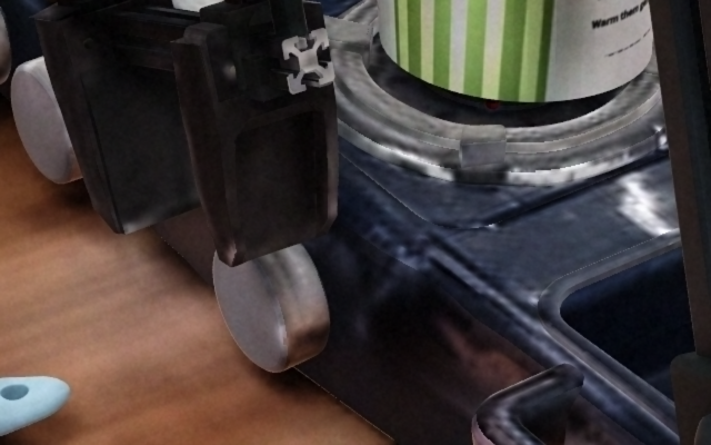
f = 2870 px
> Report the depth value at point <39, 8>.
27.0 inches.
> Report the depth value at point <32, 172>.
27.4 inches.
> Report the depth value at point <357, 434>.
24.2 inches.
> Report the depth value at point <53, 402>.
23.5 inches.
